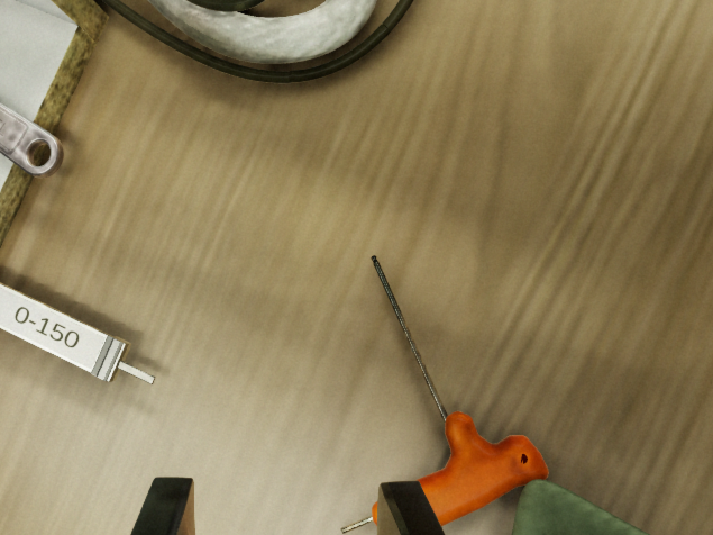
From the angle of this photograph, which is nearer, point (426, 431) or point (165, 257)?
point (426, 431)

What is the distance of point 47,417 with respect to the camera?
11.94 inches

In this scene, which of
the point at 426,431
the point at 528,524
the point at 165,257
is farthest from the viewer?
the point at 165,257

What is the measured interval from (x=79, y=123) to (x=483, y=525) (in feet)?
0.74

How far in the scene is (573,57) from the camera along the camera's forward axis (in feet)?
0.97

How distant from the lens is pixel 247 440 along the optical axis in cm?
29.1

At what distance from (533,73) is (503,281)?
3.07 inches

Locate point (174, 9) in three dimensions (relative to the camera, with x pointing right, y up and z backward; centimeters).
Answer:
(-7.1, 10.1, -30.3)

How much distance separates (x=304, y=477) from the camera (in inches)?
11.27

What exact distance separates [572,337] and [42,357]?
20.7 centimetres

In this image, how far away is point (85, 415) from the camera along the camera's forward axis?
30.1 centimetres

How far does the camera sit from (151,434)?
297 millimetres

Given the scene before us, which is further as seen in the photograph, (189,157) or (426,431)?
(189,157)

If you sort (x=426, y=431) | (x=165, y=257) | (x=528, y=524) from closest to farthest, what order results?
(x=528, y=524) → (x=426, y=431) → (x=165, y=257)

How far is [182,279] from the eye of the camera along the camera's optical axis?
30.4 centimetres

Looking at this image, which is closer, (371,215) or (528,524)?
(528,524)

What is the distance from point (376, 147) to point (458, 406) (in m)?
0.10

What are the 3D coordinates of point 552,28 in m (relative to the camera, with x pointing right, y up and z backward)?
(0.072, 0.088, -0.298)

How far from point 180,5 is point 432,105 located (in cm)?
10.6

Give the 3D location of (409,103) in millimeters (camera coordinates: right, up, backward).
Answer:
(20, 62, -301)

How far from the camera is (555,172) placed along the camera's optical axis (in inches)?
11.43

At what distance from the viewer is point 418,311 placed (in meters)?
0.29

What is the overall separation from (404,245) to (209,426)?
102 millimetres
